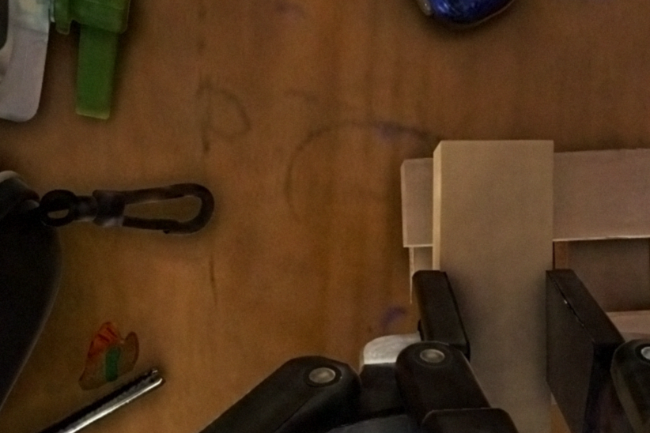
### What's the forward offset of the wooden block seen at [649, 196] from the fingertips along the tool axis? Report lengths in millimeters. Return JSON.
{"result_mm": 50}

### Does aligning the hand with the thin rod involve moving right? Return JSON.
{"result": false}

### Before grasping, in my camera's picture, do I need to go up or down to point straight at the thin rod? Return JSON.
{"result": "down"}

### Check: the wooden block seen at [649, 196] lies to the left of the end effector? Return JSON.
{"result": false}

